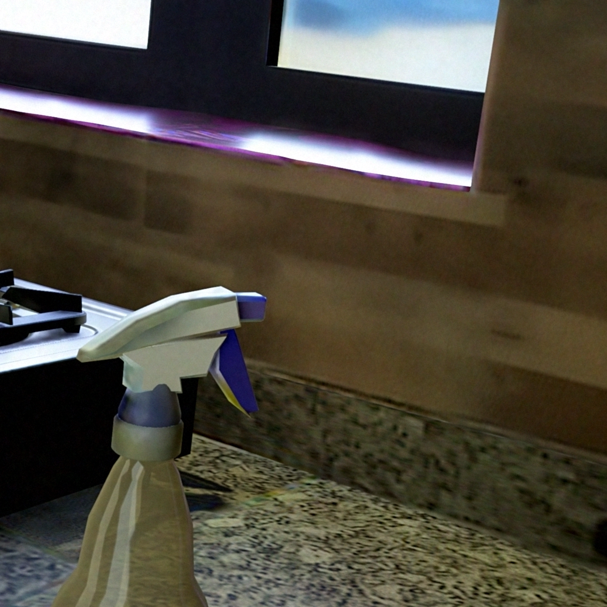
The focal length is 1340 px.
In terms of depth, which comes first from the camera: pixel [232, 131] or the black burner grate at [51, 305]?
The black burner grate at [51, 305].
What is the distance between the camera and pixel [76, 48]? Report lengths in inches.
Around 59 inches.
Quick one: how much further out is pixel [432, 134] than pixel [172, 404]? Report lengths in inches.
Around 25 inches.
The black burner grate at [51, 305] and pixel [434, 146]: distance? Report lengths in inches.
Around 17 inches.
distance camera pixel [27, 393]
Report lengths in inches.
Around 35 inches.
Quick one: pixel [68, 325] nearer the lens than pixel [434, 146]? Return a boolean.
True
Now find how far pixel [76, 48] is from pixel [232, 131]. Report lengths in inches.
Around 12 inches.
